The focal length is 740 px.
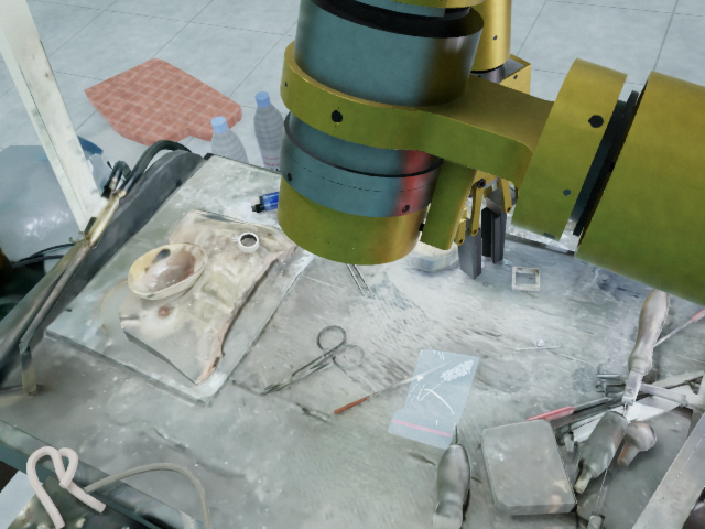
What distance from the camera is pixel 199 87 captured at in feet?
7.62

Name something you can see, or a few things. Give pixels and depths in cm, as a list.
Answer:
- reddish-orange mat [126, 97]: 234.2 cm

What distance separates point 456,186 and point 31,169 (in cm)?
210.2

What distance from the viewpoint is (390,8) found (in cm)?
27.8

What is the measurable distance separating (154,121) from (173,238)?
1501 millimetres

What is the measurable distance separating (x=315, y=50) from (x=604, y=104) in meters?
0.12

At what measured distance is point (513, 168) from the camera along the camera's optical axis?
29.7cm

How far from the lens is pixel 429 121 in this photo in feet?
0.99

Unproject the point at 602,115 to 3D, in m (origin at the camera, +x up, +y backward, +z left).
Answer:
(0.056, -0.276, -0.093)

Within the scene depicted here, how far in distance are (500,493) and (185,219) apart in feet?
1.53

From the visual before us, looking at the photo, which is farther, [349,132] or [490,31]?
[490,31]

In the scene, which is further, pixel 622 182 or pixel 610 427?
pixel 610 427

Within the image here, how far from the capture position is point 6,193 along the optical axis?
2.10 m

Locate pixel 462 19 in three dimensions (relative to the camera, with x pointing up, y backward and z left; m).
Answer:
(0.103, -0.310, -0.046)

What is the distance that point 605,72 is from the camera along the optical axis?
0.950 feet

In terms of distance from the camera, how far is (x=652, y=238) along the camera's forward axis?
0.27m

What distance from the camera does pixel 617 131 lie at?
27.9 cm

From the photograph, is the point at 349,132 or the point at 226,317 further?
the point at 226,317
